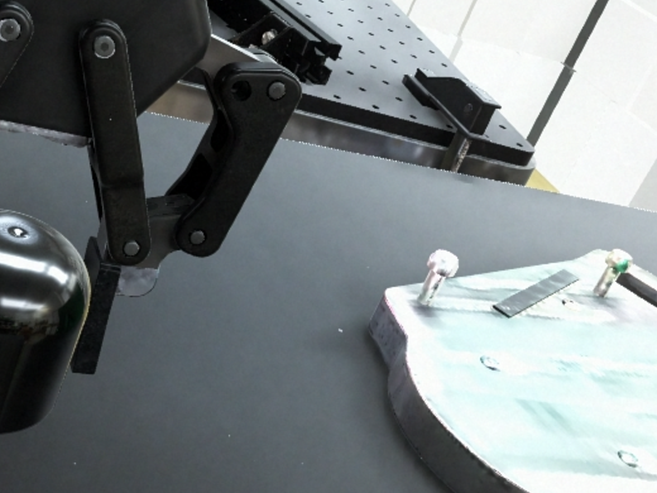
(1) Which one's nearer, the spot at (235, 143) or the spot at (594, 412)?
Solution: The spot at (235, 143)
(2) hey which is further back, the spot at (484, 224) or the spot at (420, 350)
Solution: The spot at (484, 224)
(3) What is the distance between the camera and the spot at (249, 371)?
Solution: 421 mm
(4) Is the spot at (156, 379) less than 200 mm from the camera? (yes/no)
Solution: No
